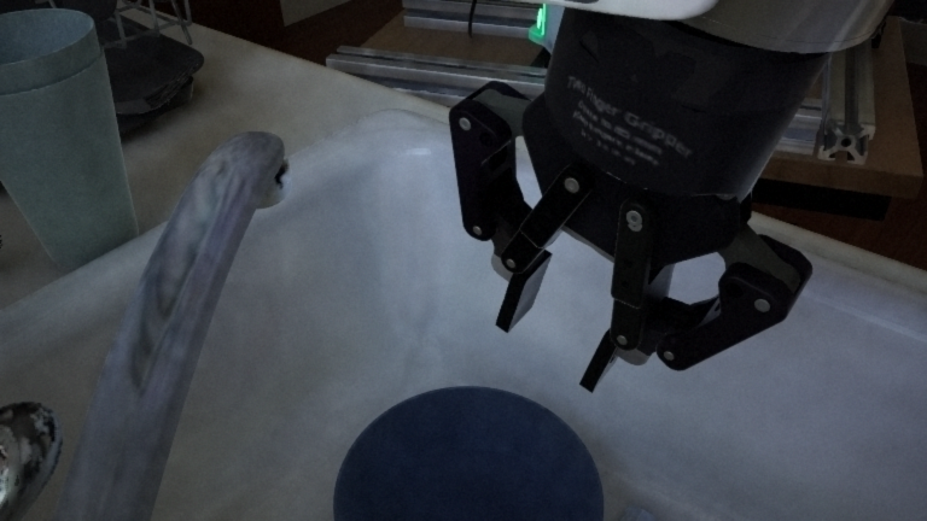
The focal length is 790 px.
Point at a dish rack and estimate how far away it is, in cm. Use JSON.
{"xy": [105, 13], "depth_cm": 60.4}
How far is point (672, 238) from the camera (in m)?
0.263
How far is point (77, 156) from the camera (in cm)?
45.6
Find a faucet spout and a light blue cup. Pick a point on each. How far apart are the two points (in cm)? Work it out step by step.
Faucet spout: pixel (130, 382), depth ≈ 23.6 cm
Light blue cup: pixel (44, 33), depth ≈ 48.2 cm
Offset across the image ≈ 23.5 cm
Depth offset = 48.2 - 23.6 = 24.6 cm
Distance = sqrt(offset across the image^2 + depth offset^2) = sqrt(23.5^2 + 24.6^2) = 34.0 cm
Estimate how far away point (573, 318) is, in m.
0.567
